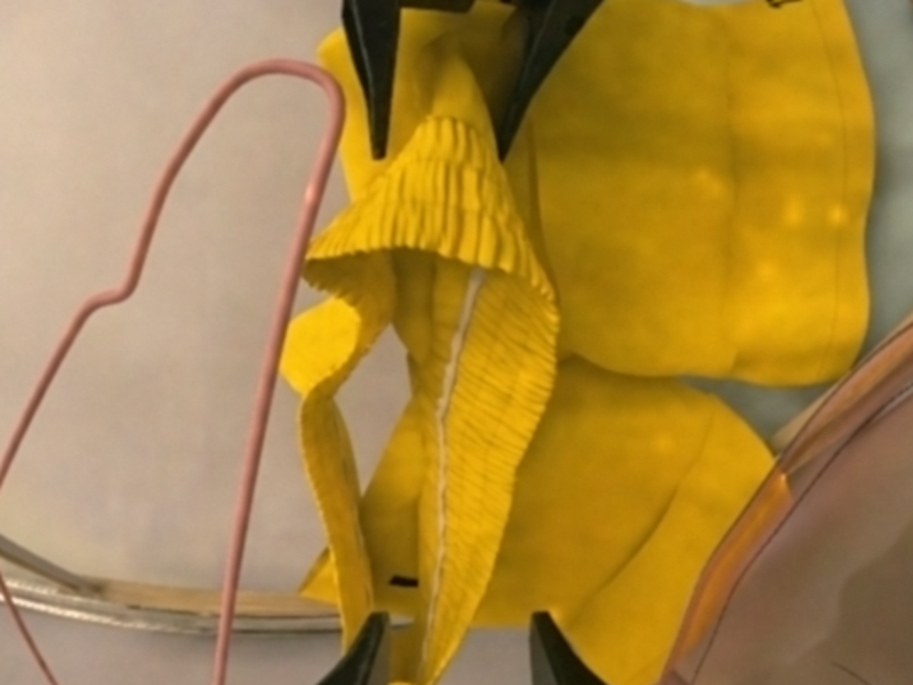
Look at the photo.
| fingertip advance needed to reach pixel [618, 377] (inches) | 7 |
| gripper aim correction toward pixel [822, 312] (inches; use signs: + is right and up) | 8, 4 |
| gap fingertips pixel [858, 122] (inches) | 12 |
